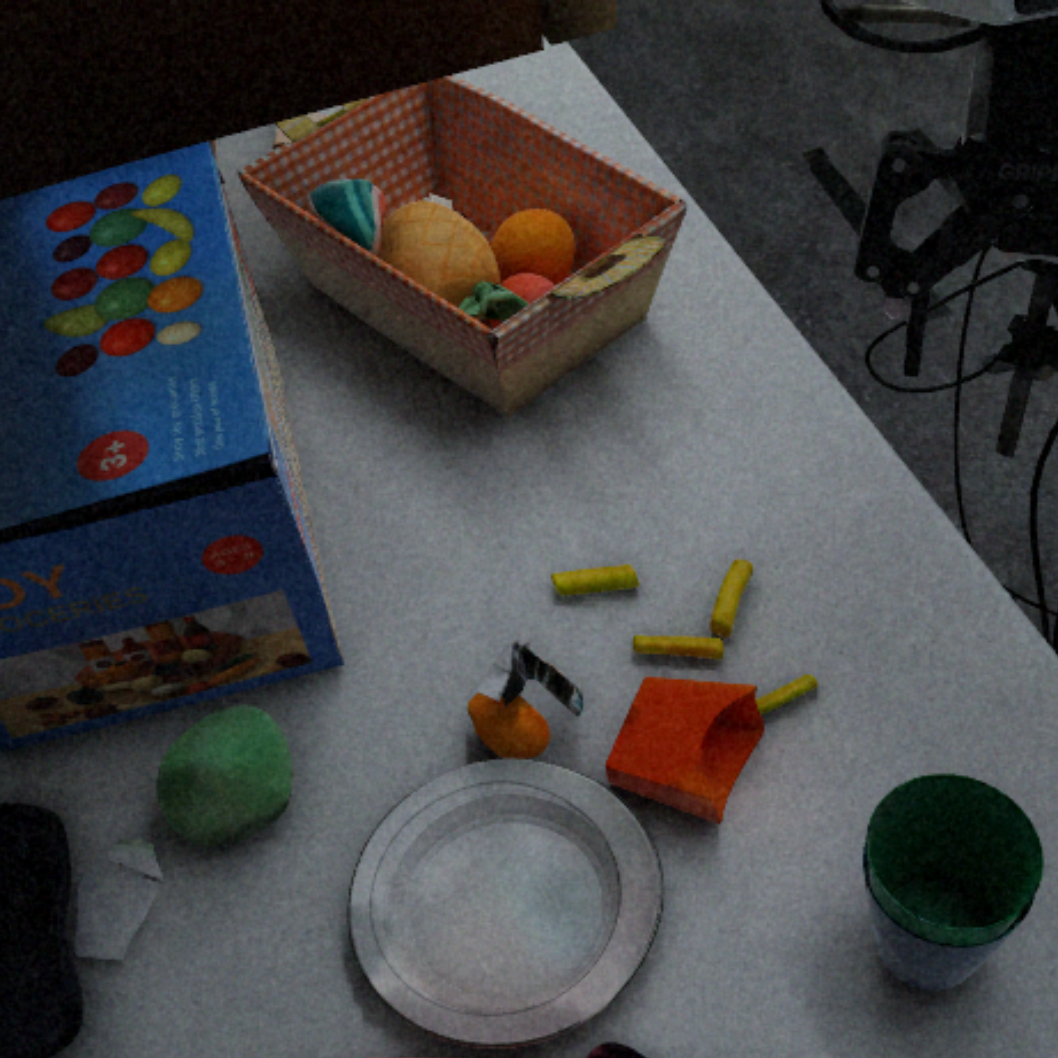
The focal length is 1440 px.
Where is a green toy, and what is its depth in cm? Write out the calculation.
Pixel: (196, 776)
Edges: (160, 810), (289, 746)
Size in pixels = √((289 − 160)² + (810 − 746)²) = 144 px
Actual size ≈ 7.3 cm
Depth = focal length × actual size ÷ size in pixels = 1440 × 7.3 ÷ 144 = 73.0 cm
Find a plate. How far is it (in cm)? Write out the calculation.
Pixel: (471, 960)
Edges: (348, 904), (663, 904)
Size in pixels = 663 − 348 = 315 px
Actual size ≈ 15.9 cm
Depth = focal length × actual size ÷ size in pixels = 1440 × 15.9 ÷ 315 = 72.7 cm
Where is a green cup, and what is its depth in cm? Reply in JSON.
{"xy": [951, 893], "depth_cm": 72.3}
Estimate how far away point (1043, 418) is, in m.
2.19
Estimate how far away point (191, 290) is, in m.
0.79
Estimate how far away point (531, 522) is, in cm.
91.7
